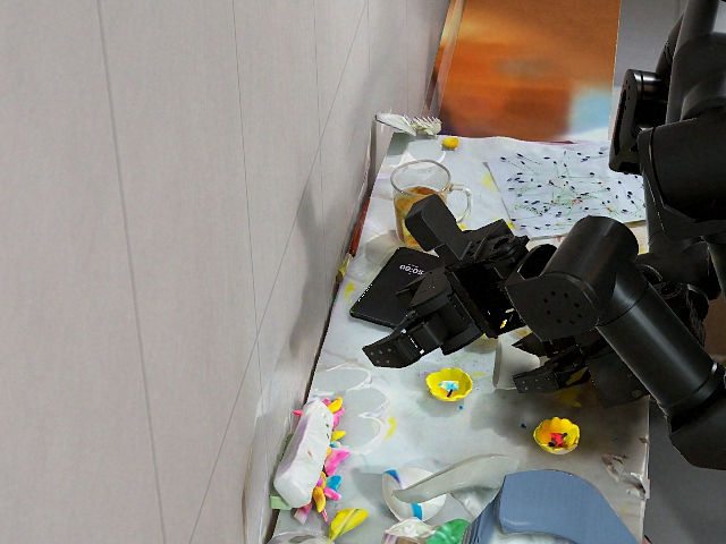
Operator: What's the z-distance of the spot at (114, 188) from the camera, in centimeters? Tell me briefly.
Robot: Estimated at 142 cm.
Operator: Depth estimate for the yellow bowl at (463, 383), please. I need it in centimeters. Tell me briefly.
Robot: Roughly 236 cm from the viewpoint.
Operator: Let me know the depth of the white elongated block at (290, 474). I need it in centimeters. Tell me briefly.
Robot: 216 cm.
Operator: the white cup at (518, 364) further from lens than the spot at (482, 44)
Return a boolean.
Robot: false
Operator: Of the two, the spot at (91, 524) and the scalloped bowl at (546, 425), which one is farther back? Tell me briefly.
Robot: The scalloped bowl at (546, 425).
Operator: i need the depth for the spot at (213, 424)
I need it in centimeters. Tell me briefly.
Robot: Maybe 184 cm.
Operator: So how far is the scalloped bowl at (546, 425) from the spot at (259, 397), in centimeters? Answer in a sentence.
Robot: I get 41 cm.
